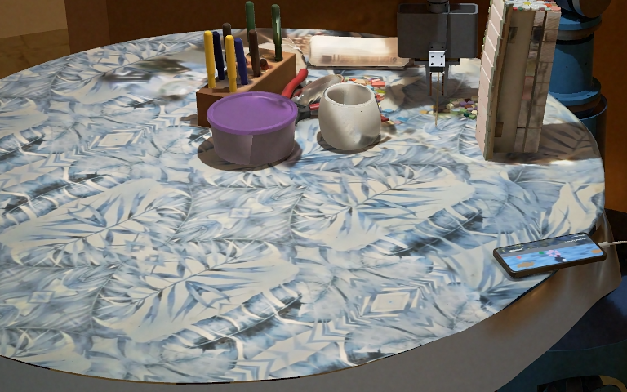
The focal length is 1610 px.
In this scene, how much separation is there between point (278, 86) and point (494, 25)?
441 mm

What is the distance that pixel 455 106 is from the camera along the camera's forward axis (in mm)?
2822

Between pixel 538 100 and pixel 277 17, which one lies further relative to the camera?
pixel 277 17

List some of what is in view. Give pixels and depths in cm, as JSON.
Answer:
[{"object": "black smartphone", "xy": [531, 263], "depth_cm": 233.8}, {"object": "white ceramic cup", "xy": [357, 107], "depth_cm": 265.9}, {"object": "dark blue rod", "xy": [239, 46], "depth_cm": 271.5}, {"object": "mosaic box", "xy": [513, 94], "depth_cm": 260.4}, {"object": "white glue bottle", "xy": [347, 46], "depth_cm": 295.9}, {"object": "purple-lidded container", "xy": [279, 145], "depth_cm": 264.9}]

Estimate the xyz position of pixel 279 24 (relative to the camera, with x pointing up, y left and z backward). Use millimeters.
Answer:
(300, 59, -2820)

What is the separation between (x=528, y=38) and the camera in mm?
2561

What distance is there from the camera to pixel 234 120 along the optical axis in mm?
2655

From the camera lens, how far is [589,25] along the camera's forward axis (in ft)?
9.470

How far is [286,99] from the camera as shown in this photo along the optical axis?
8.891 feet

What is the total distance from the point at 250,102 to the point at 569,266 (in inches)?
25.95

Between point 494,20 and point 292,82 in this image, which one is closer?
point 494,20

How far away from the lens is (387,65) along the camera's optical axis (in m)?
2.970

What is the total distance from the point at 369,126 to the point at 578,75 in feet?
1.581

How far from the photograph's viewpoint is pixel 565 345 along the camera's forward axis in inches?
117.09

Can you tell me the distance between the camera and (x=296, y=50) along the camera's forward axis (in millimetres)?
2978

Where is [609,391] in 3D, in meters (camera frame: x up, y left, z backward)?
(-0.363, -0.550, -2.998)

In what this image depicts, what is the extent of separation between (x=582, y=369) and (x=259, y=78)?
81.0 centimetres

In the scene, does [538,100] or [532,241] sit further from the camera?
[538,100]
